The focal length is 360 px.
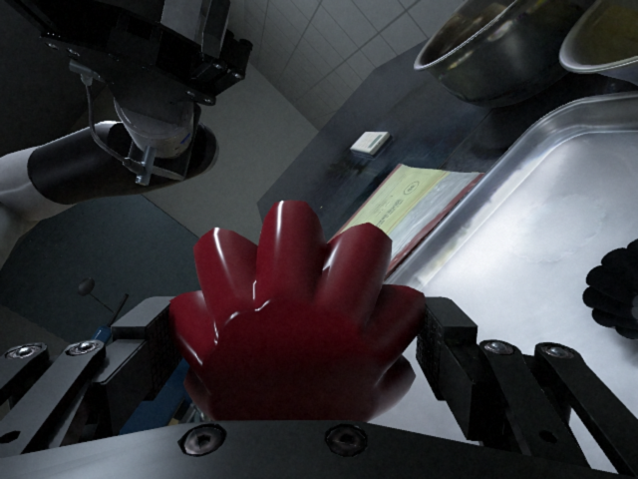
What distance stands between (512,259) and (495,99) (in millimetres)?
239

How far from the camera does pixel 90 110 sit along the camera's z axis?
0.262 meters

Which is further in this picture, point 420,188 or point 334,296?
point 420,188

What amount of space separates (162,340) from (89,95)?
0.830ft

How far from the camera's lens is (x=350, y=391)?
0.240 feet

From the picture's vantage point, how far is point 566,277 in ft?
0.795

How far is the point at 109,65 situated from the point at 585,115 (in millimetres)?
365

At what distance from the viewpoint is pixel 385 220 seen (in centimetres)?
50.7

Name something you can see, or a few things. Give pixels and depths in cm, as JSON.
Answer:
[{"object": "small white box", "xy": [372, 143], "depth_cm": 77.3}, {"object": "flower mold", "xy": [322, 335], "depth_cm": 7.1}]

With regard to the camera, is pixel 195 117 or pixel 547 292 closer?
pixel 547 292

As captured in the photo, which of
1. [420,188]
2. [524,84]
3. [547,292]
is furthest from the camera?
[420,188]

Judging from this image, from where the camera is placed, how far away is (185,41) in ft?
0.649

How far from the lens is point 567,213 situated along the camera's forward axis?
0.277 meters

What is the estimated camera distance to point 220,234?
86mm

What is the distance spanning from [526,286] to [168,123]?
0.296 metres

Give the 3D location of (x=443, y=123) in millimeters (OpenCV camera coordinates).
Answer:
(204, -191, 593)

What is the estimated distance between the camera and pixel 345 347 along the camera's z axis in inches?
2.80

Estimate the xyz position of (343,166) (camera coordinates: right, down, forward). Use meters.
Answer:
(0.061, -0.183, 0.905)
